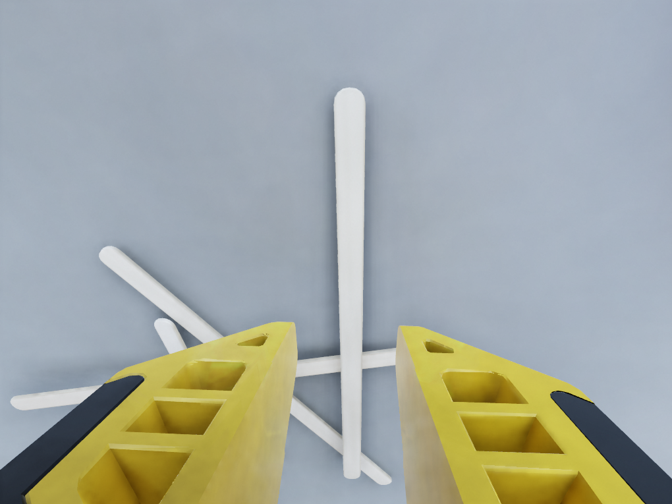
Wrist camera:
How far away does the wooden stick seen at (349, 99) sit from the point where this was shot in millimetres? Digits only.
84
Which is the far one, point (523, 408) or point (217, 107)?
point (217, 107)
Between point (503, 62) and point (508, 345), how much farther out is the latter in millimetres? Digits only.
44
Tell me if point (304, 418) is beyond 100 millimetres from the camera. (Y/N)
Y
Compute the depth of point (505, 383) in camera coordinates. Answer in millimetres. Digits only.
70
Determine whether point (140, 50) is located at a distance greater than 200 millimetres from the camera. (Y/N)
N
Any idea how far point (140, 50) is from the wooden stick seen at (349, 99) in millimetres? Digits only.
43
